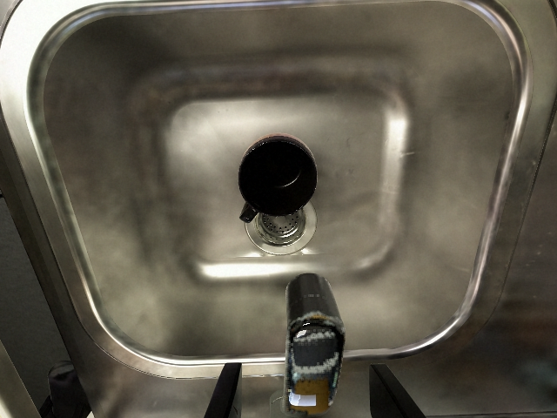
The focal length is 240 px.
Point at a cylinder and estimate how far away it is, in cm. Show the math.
Location: (320, 310)
Opposite edges: (285, 344), (344, 347)
Apparent size = √((344 − 285)² + (347 − 344)²) = 59 px
Actual size ≈ 2.3 cm
Depth = focal length × actual size ÷ apparent size = 240 × 2.3 ÷ 59 = 9.4 cm
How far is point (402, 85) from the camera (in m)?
0.307
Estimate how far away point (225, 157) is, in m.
0.352
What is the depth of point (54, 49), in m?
0.184
